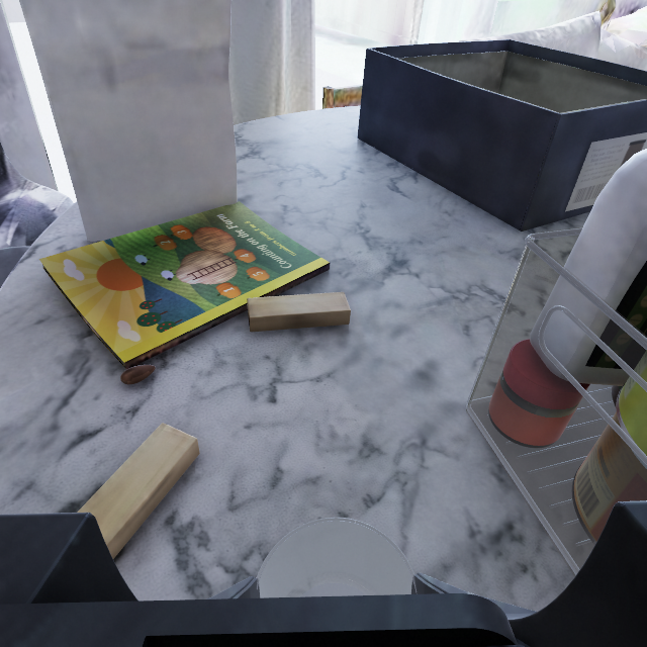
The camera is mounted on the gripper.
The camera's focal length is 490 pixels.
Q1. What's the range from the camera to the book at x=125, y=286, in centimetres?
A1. 37.7 centimeters

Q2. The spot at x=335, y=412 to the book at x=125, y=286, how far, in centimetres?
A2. 19.3 centimeters

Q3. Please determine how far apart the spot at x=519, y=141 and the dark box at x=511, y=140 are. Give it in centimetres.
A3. 1.0 centimeters

